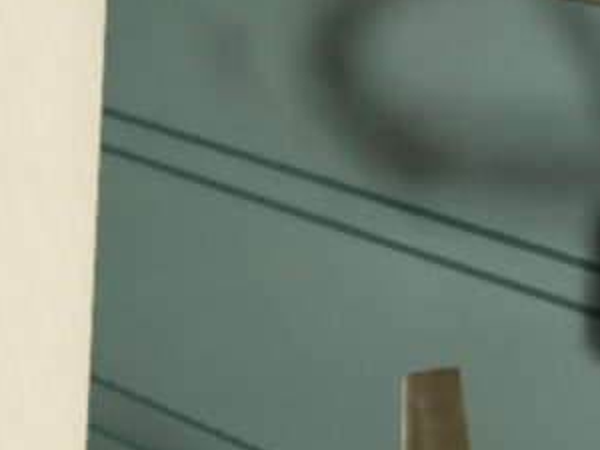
Input: Camera distance of the point at [485, 99]? (in inches) Digits only.
Output: 9.9
Input: Is the point at [161, 107] further away from the camera than the point at [433, 113]?
Output: yes
Input: What's the as-the-crow-flies distance from the point at [535, 389] to the point at [175, 247]? (in inches) Digits only.
Output: 3.8
